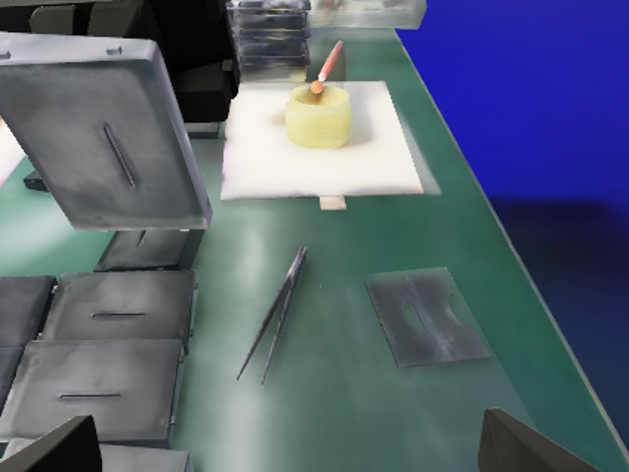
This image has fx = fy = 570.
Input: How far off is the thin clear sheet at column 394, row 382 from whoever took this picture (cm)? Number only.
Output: 29.1
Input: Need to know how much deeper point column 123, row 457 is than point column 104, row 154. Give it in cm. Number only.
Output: 4.4
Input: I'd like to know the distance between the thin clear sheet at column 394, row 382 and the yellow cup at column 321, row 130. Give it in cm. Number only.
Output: 26.5
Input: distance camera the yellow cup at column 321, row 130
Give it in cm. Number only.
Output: 49.5
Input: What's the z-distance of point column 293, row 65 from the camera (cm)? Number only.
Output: 62.5
